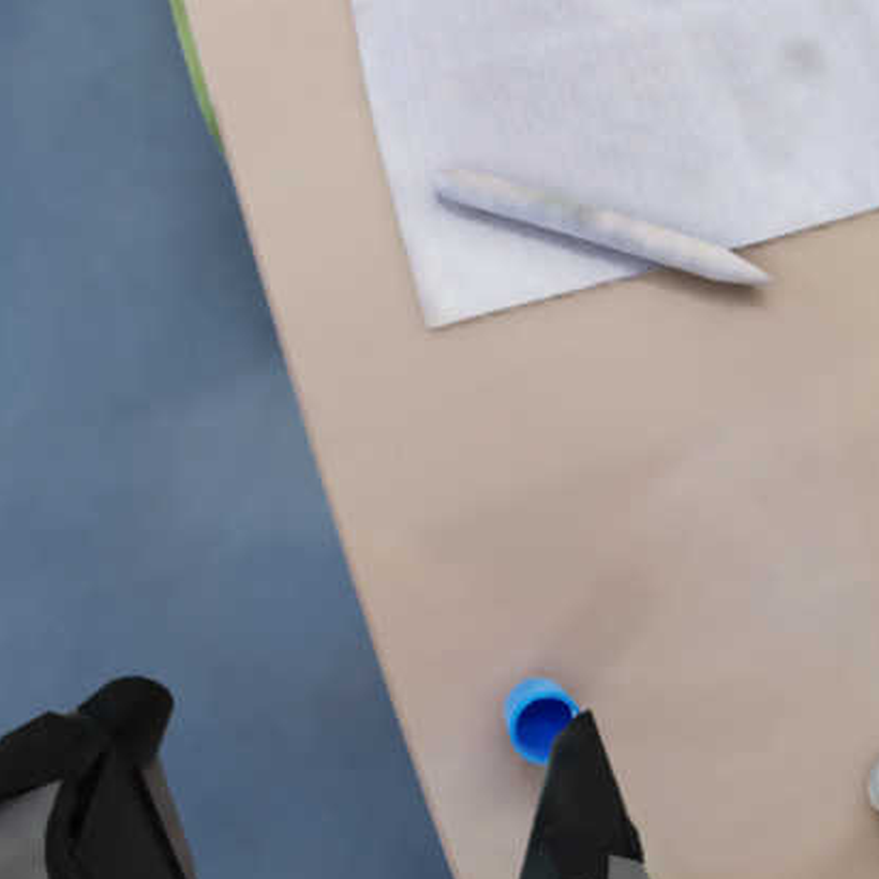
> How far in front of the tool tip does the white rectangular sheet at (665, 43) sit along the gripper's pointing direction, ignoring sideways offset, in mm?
287 mm
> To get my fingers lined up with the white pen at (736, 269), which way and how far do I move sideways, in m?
right by 0.133 m
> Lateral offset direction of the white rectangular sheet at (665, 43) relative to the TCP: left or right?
right
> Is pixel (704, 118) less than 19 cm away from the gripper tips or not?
no
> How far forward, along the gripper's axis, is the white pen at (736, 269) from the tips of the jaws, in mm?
207 mm
